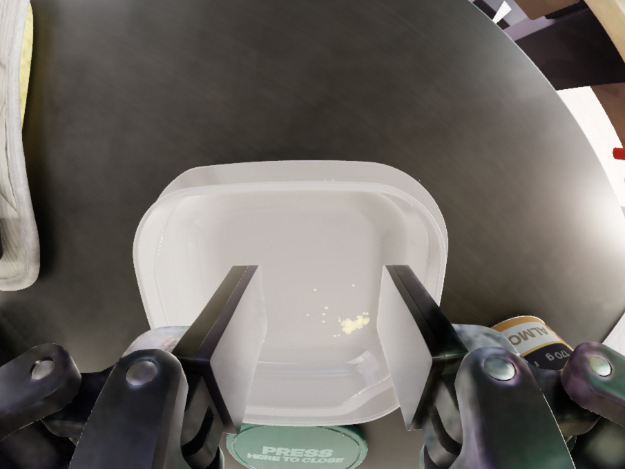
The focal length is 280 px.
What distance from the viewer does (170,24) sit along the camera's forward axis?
0.244 ft

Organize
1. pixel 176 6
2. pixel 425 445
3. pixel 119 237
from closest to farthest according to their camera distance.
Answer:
pixel 425 445 < pixel 176 6 < pixel 119 237

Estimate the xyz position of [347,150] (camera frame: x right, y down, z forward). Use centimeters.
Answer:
(1.2, -2.8, 8.9)

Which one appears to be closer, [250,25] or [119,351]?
[250,25]

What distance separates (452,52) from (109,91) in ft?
0.445

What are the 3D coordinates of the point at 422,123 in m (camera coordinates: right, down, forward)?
(0.039, -0.039, 0.086)

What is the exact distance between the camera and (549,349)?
0.262ft

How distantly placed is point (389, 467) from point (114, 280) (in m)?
0.219

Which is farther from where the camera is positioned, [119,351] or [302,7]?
[119,351]

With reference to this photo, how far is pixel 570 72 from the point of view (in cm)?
17.5

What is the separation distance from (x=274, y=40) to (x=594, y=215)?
178 mm

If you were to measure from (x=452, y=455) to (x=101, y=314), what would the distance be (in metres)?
0.156

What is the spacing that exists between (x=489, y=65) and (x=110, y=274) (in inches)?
7.32

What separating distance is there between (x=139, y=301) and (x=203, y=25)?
0.389 ft

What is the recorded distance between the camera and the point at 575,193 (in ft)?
0.299

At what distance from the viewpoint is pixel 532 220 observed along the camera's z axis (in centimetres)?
9.5

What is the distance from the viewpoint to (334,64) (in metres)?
0.081

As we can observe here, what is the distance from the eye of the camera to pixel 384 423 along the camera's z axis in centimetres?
13.0

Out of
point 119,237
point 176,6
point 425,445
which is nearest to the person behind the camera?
point 425,445

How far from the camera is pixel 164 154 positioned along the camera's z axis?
0.294 feet

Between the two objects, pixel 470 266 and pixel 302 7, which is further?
pixel 470 266

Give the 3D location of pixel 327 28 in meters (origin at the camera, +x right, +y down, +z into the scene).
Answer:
(0.005, -0.071, 0.077)

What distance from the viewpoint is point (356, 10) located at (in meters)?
0.074
